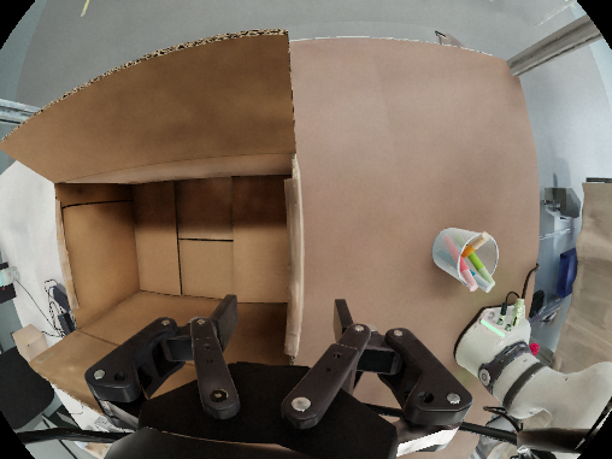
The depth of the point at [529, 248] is 41 cm.
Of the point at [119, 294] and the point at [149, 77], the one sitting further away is the point at [119, 294].
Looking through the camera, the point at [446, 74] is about 37 cm away.
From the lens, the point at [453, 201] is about 40 cm away.
